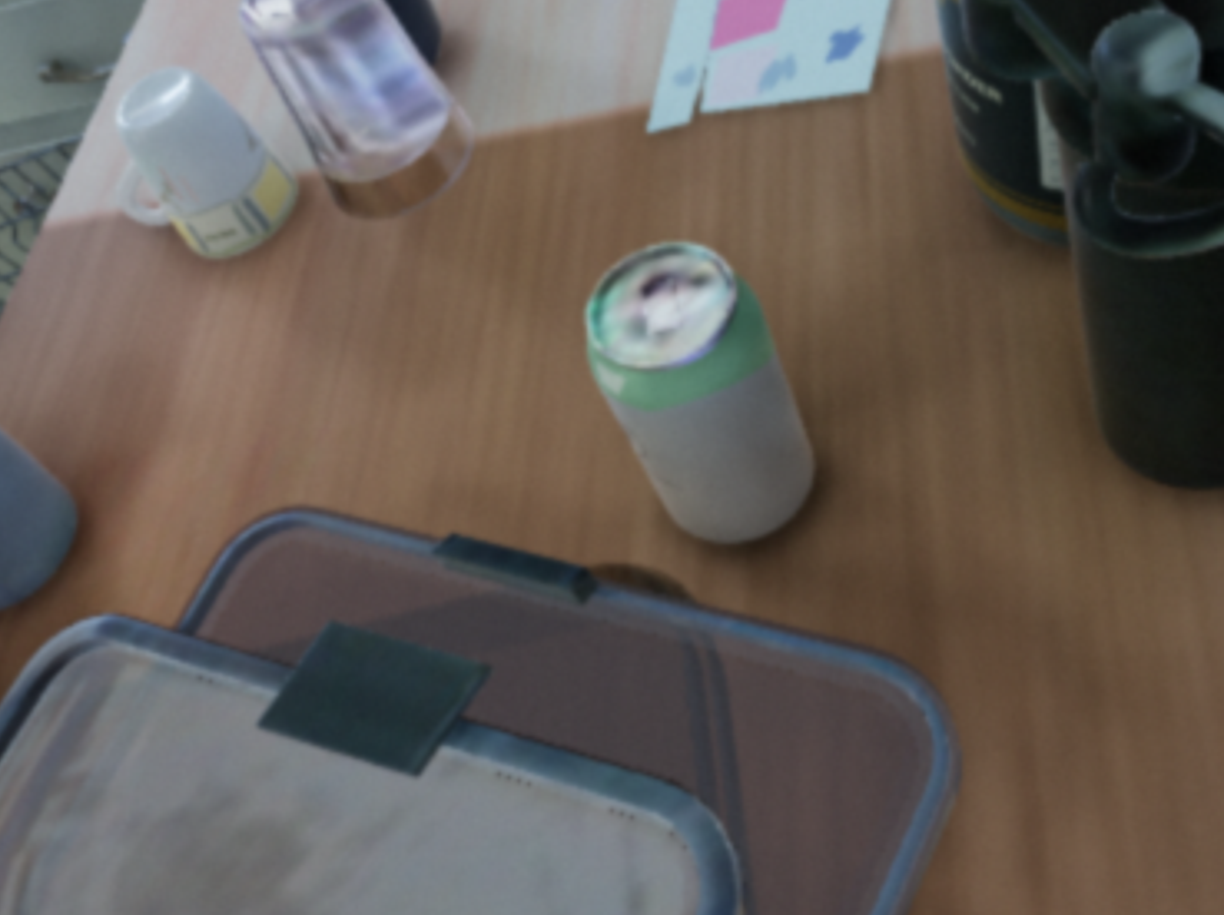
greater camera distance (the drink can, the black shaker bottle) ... The drink can.
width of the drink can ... 2.4 inches.
